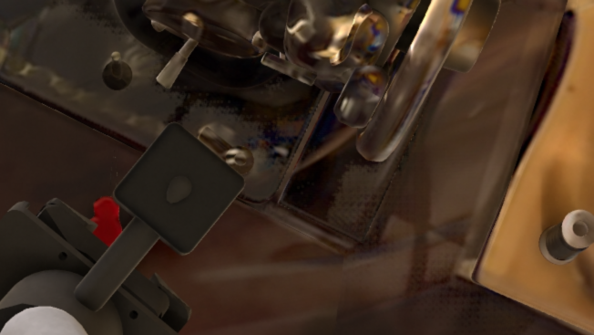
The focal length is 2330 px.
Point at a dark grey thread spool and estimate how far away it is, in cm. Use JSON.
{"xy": [560, 243], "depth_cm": 111.5}
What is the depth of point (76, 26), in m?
1.159
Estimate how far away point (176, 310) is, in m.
1.042
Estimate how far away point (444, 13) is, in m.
0.947
